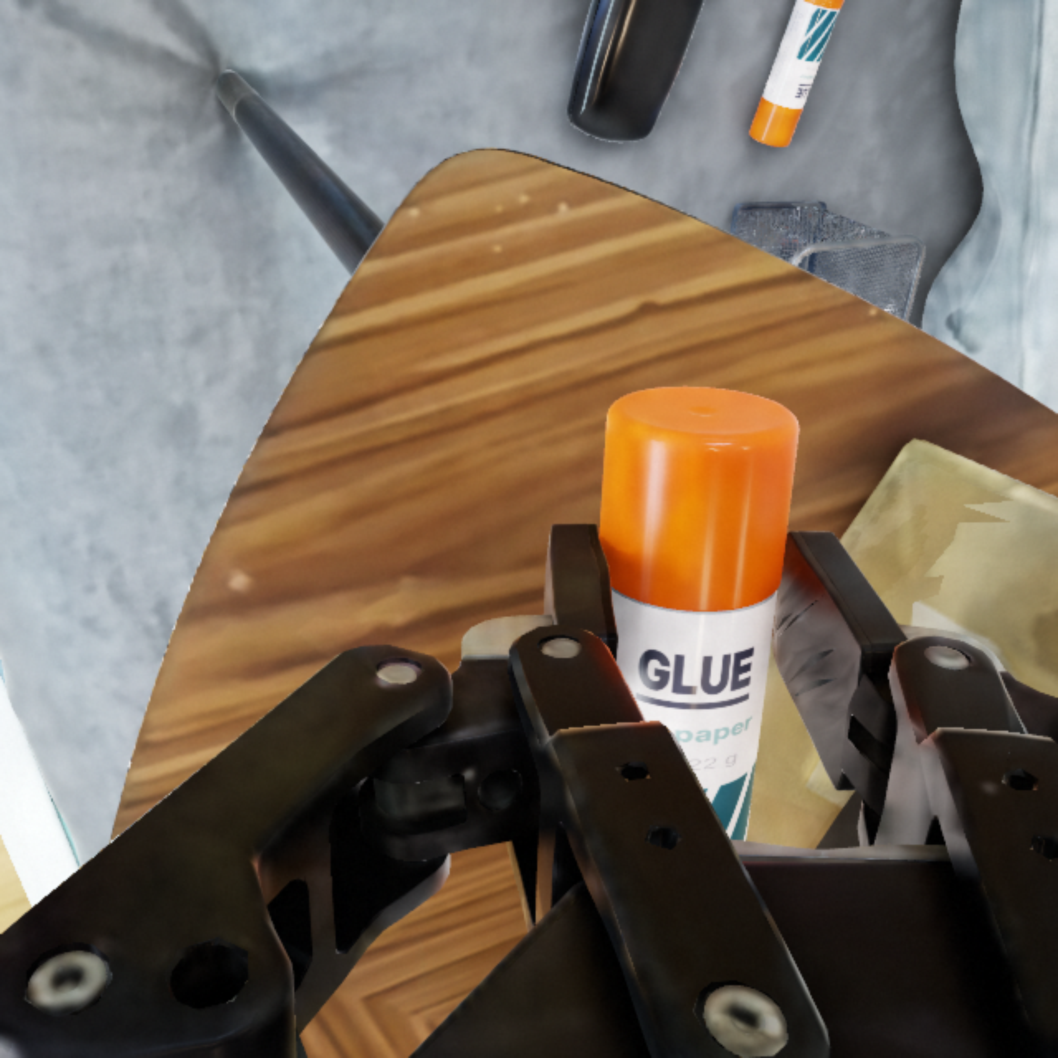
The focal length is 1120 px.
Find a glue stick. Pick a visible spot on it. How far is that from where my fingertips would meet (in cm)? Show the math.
Where the fingertips would meet: at (680, 583), depth ~ 17.3 cm
Glue stick: at (804, 38), depth ~ 68.4 cm
Forward = object depth - fingertip depth = 68.4 - 17.3 = 51.1 cm
Right of the fingertips ~ 14.5 cm
Down from the fingertips ~ -30.9 cm
Straight-line distance = sqrt(forward**2 + right**2 + down**2) = sqrt(51.1**2 + 14.5**2 + (-30.9)**2) = 61.5 cm
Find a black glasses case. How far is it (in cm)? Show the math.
Pixel: (648, 33)
Edge pixels: (578, 49), (675, 77)
Span in pixels = sqrt((675 - 578)**2 + (77 - 49)**2) = 101 px
Actual span ~ 6.3 cm
Depth = focal length * actual span / span in pixels = 1120 * 6.3 / 101 = 69.9 cm
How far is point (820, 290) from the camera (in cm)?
24.0
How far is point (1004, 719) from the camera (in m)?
0.12
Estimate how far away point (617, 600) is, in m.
0.16
